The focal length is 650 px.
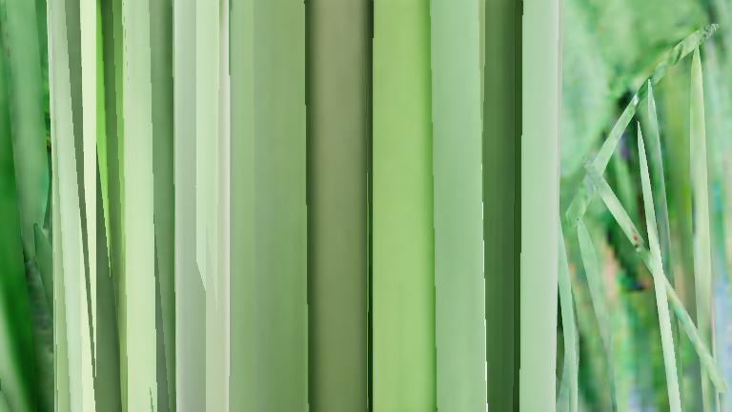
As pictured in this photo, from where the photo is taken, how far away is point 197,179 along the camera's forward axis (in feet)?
0.21

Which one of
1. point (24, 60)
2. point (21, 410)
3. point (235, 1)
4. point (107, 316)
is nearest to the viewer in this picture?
point (235, 1)

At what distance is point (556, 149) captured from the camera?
2.52 inches

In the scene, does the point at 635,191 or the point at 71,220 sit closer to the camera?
the point at 71,220

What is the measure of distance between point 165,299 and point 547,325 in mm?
100

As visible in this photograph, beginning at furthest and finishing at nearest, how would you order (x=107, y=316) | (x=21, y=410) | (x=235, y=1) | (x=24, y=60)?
(x=24, y=60) > (x=21, y=410) > (x=107, y=316) > (x=235, y=1)

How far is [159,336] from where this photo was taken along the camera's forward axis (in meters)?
0.14

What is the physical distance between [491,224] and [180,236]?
0.101 feet

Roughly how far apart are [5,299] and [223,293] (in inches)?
5.22

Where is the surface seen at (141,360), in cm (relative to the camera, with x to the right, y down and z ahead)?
(-4.7, 3.2, 13.7)

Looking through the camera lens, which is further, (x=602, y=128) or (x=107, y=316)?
(x=602, y=128)

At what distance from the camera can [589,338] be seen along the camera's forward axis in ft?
0.54

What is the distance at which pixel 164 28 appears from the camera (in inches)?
5.70

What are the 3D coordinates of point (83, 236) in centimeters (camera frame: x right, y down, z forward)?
(-6.0, 0.6, 13.9)

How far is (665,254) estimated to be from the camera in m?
0.16

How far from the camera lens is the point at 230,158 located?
0.203ft

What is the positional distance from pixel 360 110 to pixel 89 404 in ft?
0.36

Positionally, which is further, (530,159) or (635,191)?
(635,191)

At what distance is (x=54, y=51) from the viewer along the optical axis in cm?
14.5

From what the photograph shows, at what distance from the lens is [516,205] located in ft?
0.20

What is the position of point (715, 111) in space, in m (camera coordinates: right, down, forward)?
(0.095, -0.026, 0.178)

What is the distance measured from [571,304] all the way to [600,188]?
0.096 feet
